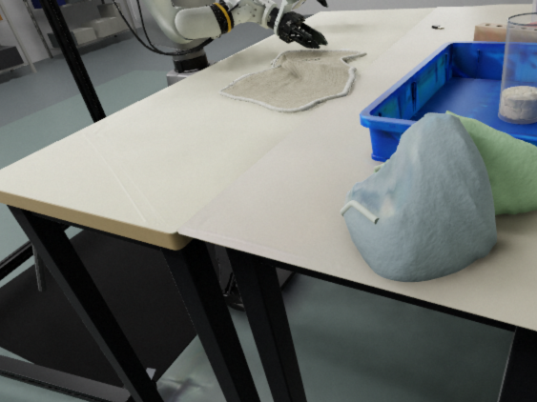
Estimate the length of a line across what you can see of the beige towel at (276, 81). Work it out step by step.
Real span ≈ 25.7 cm
Edges: (231, 82), (355, 80)
Span in the image = √((355 - 231)² + (82 - 80)²) = 124 px
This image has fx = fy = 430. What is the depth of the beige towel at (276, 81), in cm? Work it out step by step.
Depth = focal length × real span / span in the image = 430 × 25.7 / 124 = 89.1 cm
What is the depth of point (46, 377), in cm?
113.3
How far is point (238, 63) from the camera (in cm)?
103.9
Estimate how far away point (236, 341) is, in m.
0.664
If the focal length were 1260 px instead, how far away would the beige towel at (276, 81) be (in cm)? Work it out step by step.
Depth = focal length × real span / span in the image = 1260 × 25.7 / 124 = 261.1 cm
